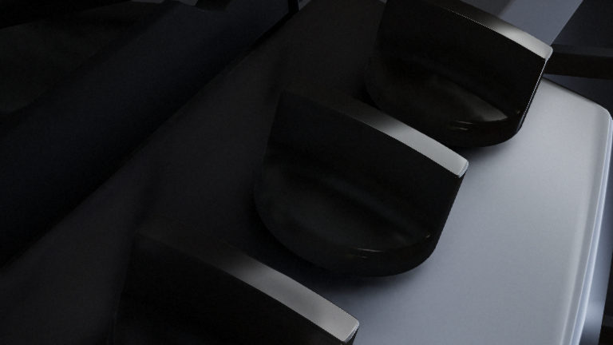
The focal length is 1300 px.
**How wide must the gripper open to fit around the stove knob at x=334, y=188, in cm? Tell me briefly.**
Maybe 5.1 cm.

**What's the camera's distance to the stove knob at x=334, y=188, in cm? Tell me briefly.**
The depth is 33.1 cm.

